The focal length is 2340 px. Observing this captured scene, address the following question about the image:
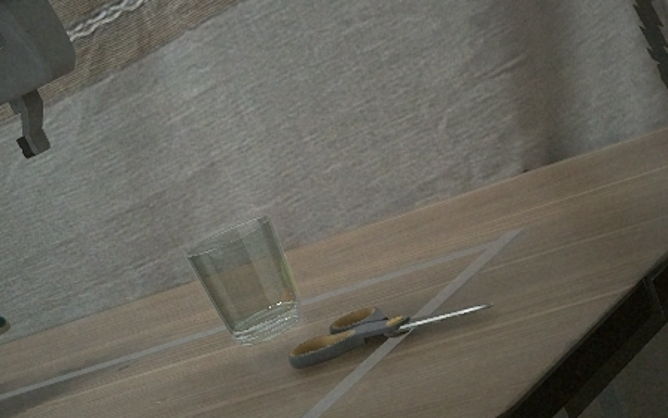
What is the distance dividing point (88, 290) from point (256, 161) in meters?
0.278

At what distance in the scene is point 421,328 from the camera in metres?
1.716

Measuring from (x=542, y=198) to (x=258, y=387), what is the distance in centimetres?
36.3

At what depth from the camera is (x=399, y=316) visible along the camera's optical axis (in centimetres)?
179.1

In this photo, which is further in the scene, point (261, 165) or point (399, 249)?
point (261, 165)

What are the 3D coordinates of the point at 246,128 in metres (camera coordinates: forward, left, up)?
(2.304, 0.086, 0.079)

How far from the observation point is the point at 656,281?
158.1 centimetres

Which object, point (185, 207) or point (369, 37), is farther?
point (185, 207)

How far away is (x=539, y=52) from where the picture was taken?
83.79 inches

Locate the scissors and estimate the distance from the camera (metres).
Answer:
[342, 341], 1.733 metres

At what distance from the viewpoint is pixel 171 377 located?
1.955 metres

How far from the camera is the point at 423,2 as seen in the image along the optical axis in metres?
2.152

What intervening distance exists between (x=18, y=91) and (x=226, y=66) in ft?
1.763

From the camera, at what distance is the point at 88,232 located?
244.1 centimetres

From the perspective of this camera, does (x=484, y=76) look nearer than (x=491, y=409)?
No

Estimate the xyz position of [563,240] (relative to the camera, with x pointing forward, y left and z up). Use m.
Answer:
(1.797, -0.176, -0.024)

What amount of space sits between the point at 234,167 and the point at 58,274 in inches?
10.66

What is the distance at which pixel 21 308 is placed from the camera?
2.527 m

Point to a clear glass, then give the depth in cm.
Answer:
(247, 249), 190.1 cm
